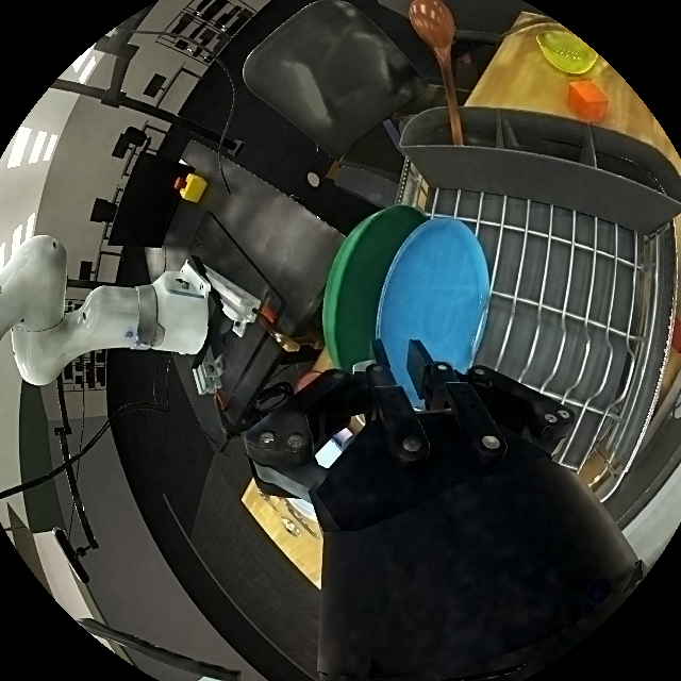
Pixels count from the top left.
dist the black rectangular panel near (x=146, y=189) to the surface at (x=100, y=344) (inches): 26
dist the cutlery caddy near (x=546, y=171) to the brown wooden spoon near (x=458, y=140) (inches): 4
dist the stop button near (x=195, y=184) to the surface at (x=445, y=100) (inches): 31
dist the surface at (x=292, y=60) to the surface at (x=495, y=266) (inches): 31
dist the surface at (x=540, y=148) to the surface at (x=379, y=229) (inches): 9
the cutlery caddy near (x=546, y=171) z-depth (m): 0.16
